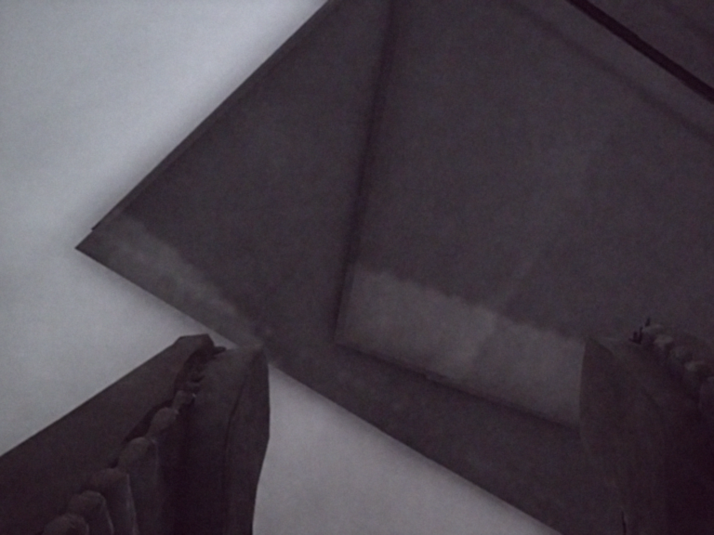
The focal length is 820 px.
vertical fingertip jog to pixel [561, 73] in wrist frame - 1.2 centimetres up
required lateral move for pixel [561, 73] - right
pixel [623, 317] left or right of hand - right
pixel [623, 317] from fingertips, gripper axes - 4.0 centimetres right, 2.6 centimetres down, 5.2 centimetres forward
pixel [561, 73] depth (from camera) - 14.3 centimetres
